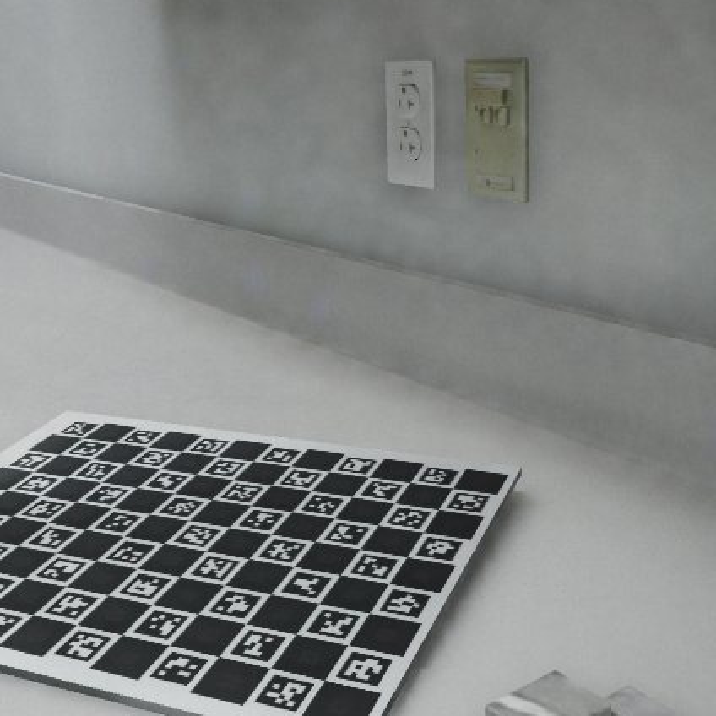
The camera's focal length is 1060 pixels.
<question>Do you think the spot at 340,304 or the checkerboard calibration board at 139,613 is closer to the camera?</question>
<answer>the checkerboard calibration board at 139,613</answer>
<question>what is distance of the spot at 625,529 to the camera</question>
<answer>69.8 cm</answer>
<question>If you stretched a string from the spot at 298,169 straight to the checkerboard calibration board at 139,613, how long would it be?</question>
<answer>63.2 cm</answer>
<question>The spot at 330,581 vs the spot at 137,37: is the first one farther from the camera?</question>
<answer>no</answer>
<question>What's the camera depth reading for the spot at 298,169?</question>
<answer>112.2 cm</answer>
